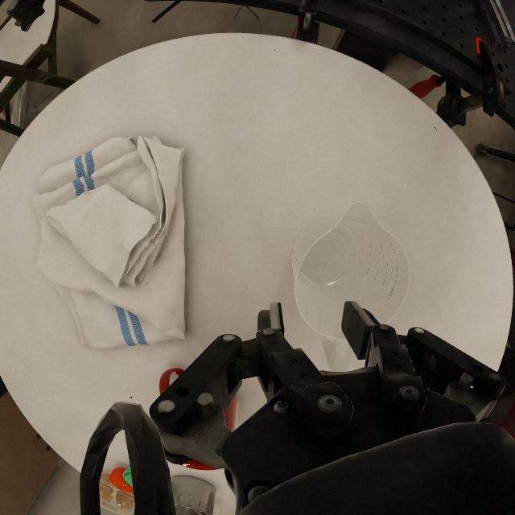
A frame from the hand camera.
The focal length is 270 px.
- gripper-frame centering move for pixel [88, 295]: 22.2 cm to the left, 2.4 cm down
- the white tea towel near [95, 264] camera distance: 21.9 cm
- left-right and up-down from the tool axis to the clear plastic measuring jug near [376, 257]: 6.4 cm to the right, 2.6 cm up
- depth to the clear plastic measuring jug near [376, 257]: 21.0 cm
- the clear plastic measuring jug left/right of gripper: Right
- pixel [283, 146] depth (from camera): 22.4 cm
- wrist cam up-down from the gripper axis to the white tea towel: 1.8 cm up
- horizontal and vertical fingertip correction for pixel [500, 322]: 31.4 cm to the right, 7.7 cm down
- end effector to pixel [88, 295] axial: 7.5 cm
